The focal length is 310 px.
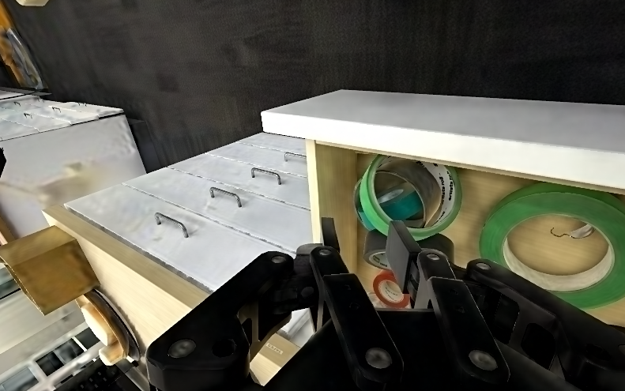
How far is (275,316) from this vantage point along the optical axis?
0.396 ft

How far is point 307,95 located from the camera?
1.268 meters

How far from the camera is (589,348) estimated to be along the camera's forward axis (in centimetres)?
8.2

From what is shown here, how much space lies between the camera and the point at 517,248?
0.298m

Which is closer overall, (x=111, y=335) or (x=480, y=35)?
(x=111, y=335)

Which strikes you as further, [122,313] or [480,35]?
[480,35]

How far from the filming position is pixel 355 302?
0.088 meters

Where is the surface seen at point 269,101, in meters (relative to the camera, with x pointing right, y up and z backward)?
(-0.187, 0.414, -1.408)

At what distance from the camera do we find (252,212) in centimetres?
72.5

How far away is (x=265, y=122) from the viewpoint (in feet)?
0.956

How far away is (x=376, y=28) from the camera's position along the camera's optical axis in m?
1.003

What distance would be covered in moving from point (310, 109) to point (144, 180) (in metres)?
0.822

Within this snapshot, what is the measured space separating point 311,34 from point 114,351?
115.3 cm

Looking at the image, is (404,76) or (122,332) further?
(404,76)

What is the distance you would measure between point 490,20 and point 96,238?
1.080 meters

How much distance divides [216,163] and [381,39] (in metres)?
0.664

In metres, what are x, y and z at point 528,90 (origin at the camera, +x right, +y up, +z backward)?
(0.586, 0.284, -0.820)
